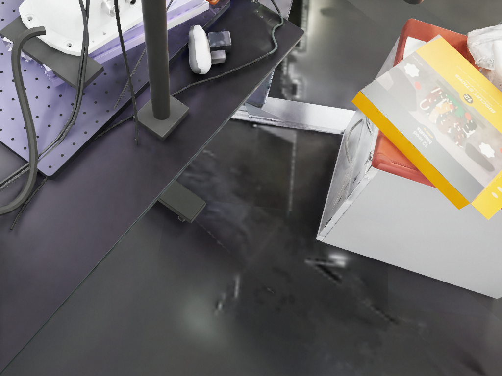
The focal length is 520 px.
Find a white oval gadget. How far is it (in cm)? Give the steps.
Location: (201, 46)
Edges: (188, 50), (209, 48)
Size in the image = sqrt((209 - 188)**2 + (50 - 48)**2) = 21 px
True size ~ 3.5 cm
Depth = focal length * true size / size in the image = 520 * 3.5 / 21 = 86.7 cm
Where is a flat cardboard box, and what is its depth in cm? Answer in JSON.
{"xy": [441, 124], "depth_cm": 104.5}
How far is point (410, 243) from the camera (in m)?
1.37
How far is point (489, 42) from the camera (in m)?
1.12
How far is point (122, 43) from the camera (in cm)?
66.4
